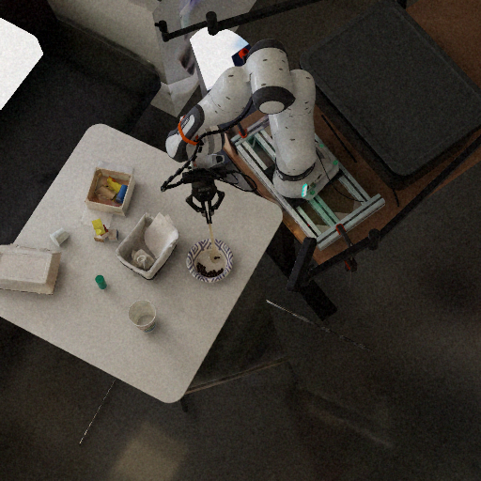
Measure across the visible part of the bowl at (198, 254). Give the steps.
Actual size: about 15.2 cm
Edge pixels: (189, 250), (230, 270)
Size in pixels = sqrt((230 - 189)^2 + (270 - 250)^2) = 46 px
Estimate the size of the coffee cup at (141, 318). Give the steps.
Actual size: about 10.2 cm
Edge pixels: (141, 299), (141, 331)
Size in pixels = 331 - 299 = 32 px
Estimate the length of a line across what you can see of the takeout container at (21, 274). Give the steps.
Actual size: about 14.6 cm
Edge pixels: (26, 291), (31, 248)
Size in pixels = sqrt((31 - 26)^2 + (291 - 248)^2) = 43 px
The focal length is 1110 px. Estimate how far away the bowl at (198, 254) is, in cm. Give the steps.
Distance = focal length * actual size / size in pixels = 1110 * 15.2 / 46 = 366.8 cm
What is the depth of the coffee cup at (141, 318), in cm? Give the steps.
Distance = focal length * actual size / size in pixels = 1110 * 10.2 / 32 = 353.8 cm
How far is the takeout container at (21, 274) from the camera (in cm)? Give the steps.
Distance = focal length * actual size / size in pixels = 1110 * 14.6 / 43 = 376.9 cm
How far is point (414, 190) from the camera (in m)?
3.698
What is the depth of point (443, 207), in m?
4.436
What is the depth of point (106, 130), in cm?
383.9
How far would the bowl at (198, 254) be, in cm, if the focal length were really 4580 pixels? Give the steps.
Distance = focal length * actual size / size in pixels = 4580 * 15.2 / 46 = 1513.4 cm
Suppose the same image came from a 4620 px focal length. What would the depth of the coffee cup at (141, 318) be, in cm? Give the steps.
Distance = focal length * actual size / size in pixels = 4620 * 10.2 / 32 = 1472.6 cm
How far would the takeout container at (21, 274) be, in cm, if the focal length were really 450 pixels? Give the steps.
Distance = focal length * actual size / size in pixels = 450 * 14.6 / 43 = 152.8 cm
